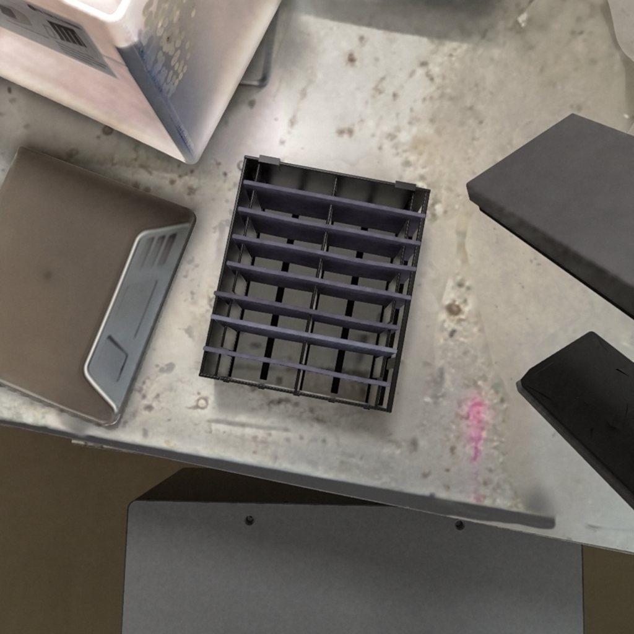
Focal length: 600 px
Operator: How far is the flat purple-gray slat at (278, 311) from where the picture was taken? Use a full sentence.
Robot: The depth of the flat purple-gray slat at (278, 311) is 36.4 cm.
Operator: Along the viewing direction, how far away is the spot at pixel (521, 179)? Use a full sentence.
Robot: The spot at pixel (521, 179) sits 10.8 cm from the camera.
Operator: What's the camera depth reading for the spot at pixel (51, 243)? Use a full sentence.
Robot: The range from the camera to the spot at pixel (51, 243) is 39.0 cm.
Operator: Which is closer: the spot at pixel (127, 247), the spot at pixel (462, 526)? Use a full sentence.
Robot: Measured from the camera, the closer of the spot at pixel (127, 247) and the spot at pixel (462, 526) is the spot at pixel (127, 247).
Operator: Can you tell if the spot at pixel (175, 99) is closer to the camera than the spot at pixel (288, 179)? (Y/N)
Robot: Y
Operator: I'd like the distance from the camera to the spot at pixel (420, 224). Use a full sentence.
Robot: The distance from the camera to the spot at pixel (420, 224) is 34.9 cm.
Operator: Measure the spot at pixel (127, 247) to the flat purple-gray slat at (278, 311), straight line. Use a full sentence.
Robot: Between the spot at pixel (127, 247) and the flat purple-gray slat at (278, 311), the distance is 10.9 cm.
